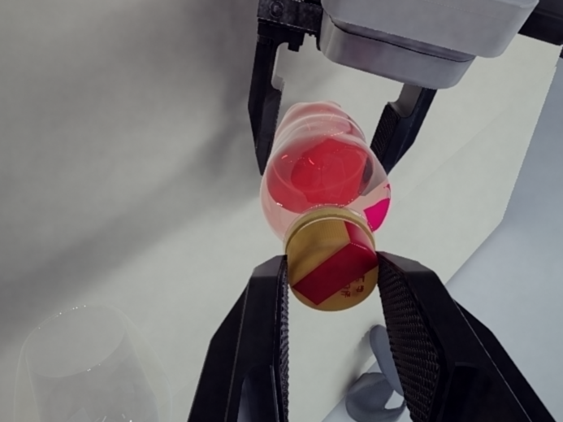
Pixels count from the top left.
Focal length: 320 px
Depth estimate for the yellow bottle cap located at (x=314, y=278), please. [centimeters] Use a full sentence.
From the viewpoint of this photo, the yellow bottle cap located at (x=314, y=278) is 9.8 centimeters away.
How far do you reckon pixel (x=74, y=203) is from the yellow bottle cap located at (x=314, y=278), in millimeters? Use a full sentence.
The segment joining pixel (x=74, y=203) and the yellow bottle cap located at (x=314, y=278) has a length of 140 millimeters.
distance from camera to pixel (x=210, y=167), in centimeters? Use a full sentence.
The camera is separated from pixel (x=210, y=167) by 21.1 centimeters.
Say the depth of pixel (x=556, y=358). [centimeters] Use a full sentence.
Looking through the camera, pixel (x=556, y=358) is about 60.0 centimeters away.
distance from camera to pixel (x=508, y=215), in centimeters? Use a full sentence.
Along the camera's viewing axis, pixel (x=508, y=215) is 87.3 centimeters out.
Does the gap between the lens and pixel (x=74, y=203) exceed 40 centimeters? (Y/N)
N
